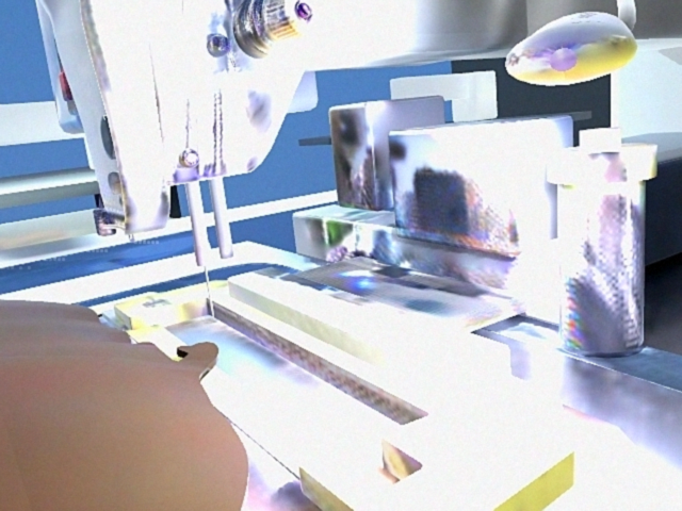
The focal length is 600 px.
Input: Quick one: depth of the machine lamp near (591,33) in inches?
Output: 4.2 inches
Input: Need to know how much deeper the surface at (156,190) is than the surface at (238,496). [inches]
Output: 3.5 inches
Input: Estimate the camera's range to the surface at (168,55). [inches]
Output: 9.0 inches
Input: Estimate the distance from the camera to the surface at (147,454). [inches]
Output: 6.3 inches
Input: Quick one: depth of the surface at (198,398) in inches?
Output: 8.5 inches
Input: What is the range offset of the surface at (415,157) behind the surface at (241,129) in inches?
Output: 3.0 inches
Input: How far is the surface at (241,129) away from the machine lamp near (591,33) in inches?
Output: 6.9 inches
